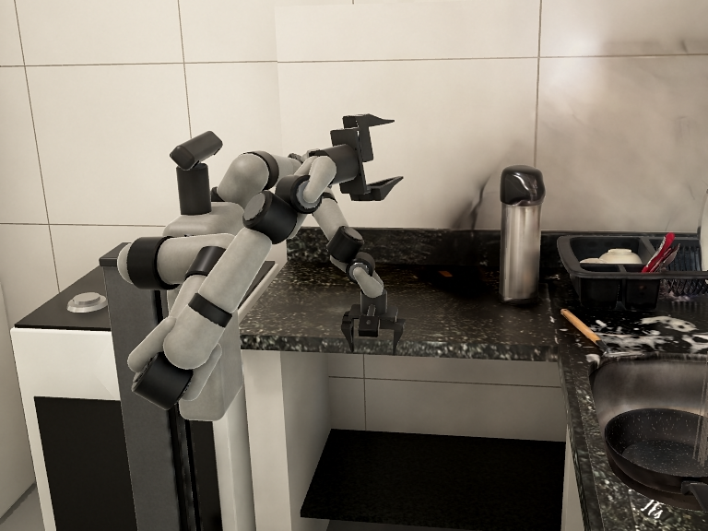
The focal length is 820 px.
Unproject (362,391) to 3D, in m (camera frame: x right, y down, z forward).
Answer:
(0.029, 0.414, 2.700)

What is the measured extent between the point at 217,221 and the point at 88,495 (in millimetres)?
1124

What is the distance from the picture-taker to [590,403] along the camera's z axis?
1633 mm

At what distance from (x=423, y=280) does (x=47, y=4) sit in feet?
4.580

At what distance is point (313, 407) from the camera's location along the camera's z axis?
2481 mm

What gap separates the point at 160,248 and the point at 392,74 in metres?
1.154

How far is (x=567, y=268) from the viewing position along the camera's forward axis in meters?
2.102

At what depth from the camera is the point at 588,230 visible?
240.1 cm

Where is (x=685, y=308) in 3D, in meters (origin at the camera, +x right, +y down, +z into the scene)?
(0.846, 0.109, 2.094)

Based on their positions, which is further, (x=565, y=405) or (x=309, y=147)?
(x=309, y=147)

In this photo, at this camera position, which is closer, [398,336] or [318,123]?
[398,336]

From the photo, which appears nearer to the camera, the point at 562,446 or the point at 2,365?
the point at 562,446

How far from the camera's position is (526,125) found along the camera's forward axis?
2338 mm

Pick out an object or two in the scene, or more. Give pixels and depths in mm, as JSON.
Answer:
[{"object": "black dish drying rack", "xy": [591, 277], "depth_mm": 2044}, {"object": "spatula", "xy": [585, 331], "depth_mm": 1944}, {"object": "flask", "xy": [519, 204], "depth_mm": 2058}]

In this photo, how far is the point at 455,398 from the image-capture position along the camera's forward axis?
2.654 m

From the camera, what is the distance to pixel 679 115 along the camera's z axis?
7.424 feet

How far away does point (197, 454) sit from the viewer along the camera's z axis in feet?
7.046

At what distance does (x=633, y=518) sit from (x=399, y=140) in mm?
1399
